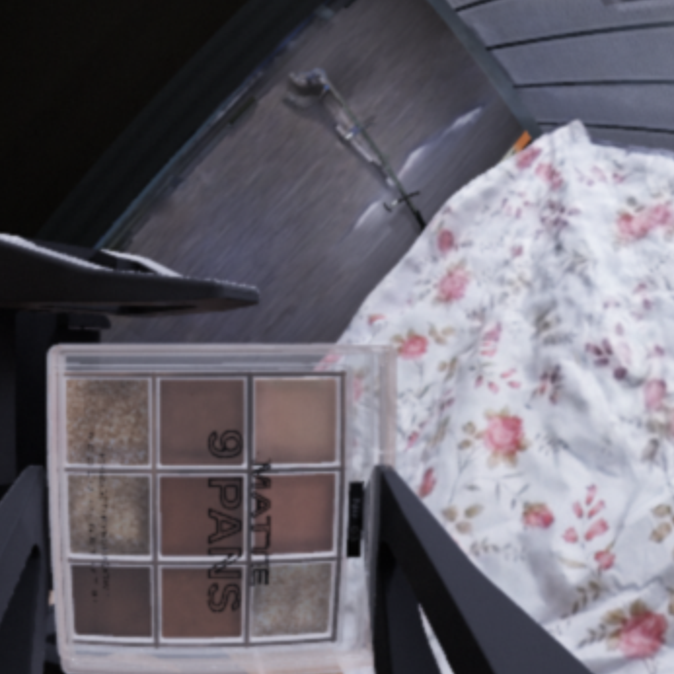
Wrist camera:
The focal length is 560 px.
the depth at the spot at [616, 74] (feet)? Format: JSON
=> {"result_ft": 5.1}
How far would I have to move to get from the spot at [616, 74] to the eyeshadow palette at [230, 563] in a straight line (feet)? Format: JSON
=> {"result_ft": 6.4}
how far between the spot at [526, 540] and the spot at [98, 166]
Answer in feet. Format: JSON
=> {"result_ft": 5.2}
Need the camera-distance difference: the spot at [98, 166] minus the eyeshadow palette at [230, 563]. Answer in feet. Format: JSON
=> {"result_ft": 4.8}
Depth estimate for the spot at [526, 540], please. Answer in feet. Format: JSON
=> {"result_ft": 1.8}
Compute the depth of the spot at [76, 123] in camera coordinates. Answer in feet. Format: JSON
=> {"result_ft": 5.2}
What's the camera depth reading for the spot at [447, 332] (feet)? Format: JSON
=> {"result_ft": 2.9}
